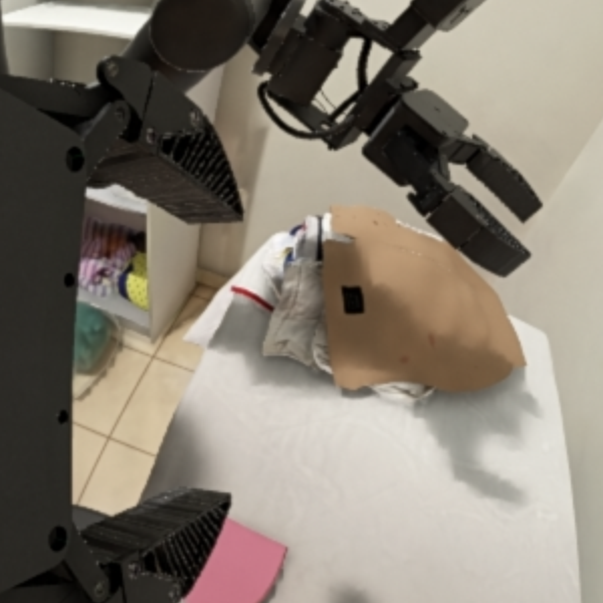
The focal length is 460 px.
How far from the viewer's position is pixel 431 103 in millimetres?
320

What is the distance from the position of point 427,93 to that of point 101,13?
51.48 inches

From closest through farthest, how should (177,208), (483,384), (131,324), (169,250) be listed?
(177,208), (483,384), (169,250), (131,324)

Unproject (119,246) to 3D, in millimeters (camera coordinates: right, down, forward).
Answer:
(-726, -235, 1725)

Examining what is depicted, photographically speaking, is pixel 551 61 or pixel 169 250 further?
pixel 169 250

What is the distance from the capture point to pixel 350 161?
146.1 centimetres

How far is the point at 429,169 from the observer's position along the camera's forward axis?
283 mm

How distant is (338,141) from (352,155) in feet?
3.793

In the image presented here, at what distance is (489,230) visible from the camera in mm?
265

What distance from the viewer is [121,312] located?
166.2 cm

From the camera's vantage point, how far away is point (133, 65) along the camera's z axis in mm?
108

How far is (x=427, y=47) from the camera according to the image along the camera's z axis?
1.155m

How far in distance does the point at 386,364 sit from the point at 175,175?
390 millimetres

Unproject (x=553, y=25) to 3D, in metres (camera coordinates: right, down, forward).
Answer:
(0.647, -0.818, 0.988)

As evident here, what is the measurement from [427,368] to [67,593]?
456 mm

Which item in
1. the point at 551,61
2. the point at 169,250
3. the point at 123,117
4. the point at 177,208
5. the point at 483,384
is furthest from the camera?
the point at 169,250

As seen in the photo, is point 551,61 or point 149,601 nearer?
point 149,601

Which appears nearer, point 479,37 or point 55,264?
point 55,264

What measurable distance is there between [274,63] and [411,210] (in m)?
1.253

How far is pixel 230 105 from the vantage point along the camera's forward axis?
1436 mm

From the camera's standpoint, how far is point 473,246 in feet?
0.908

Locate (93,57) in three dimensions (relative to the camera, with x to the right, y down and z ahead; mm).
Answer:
(-785, -903, 1409)

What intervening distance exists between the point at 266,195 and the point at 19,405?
5.299ft
